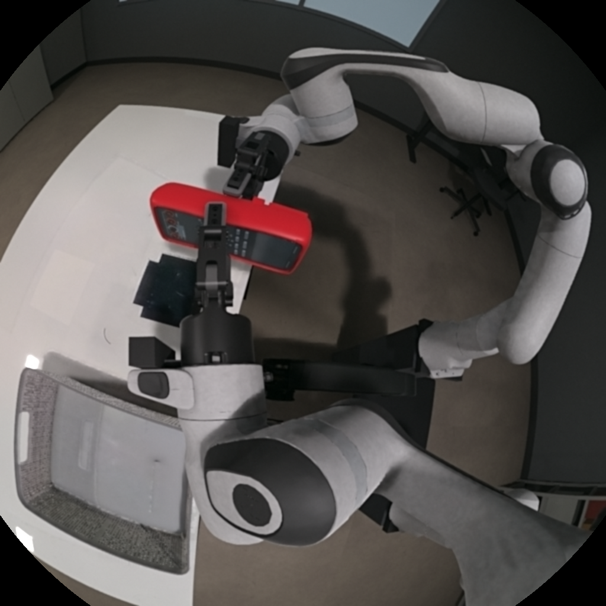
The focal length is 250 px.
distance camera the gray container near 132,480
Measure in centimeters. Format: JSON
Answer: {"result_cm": 34.2}
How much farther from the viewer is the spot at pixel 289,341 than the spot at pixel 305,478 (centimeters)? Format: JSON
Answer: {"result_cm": 119.8}
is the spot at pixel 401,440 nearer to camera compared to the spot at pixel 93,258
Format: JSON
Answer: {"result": true}
